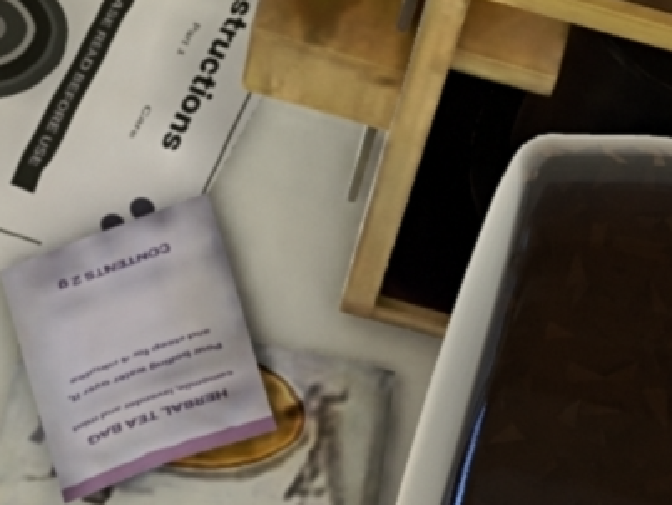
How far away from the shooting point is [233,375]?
0.788 metres

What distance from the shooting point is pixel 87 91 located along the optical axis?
82.6 cm

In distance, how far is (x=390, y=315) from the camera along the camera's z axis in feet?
2.636

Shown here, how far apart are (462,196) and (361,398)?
68 mm

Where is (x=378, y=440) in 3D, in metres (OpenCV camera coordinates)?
(0.012, 0.052, 0.791)

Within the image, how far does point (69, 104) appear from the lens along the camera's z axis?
82.4cm

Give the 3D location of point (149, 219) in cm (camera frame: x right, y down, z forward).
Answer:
(-5.3, -0.9, 80.6)

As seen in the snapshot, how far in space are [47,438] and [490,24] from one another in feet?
0.602

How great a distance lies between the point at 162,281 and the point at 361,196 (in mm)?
68

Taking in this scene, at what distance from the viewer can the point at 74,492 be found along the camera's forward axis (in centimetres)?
76.8

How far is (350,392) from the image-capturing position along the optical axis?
2.613 feet

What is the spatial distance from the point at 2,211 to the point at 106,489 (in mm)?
89

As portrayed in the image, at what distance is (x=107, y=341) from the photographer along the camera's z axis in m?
0.786

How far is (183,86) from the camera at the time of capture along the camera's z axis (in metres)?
0.831

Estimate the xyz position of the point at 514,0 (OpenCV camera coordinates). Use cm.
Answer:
(4.0, -5.7, 64.2)

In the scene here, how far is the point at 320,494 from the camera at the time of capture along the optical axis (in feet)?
2.564
